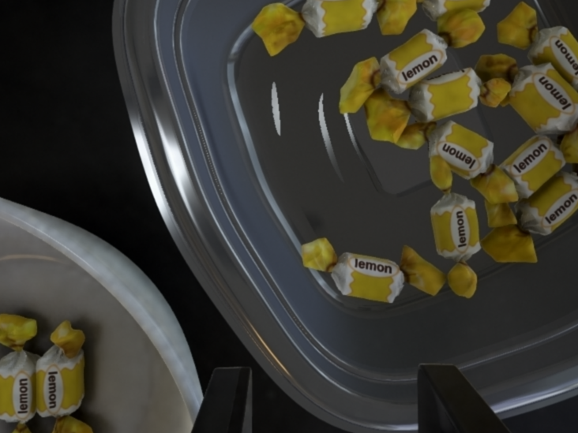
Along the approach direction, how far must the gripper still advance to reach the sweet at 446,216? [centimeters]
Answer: 7.7cm
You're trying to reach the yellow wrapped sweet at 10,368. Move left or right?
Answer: left
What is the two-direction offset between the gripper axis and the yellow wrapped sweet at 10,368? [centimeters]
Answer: left by 10.9cm, down by 2.1cm
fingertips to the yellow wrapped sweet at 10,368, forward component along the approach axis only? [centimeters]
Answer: 6.8cm
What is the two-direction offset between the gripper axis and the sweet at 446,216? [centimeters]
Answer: right by 4.8cm, up by 3.3cm
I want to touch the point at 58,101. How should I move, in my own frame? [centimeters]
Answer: left by 9.8cm, up by 7.6cm, forward by 8.7cm
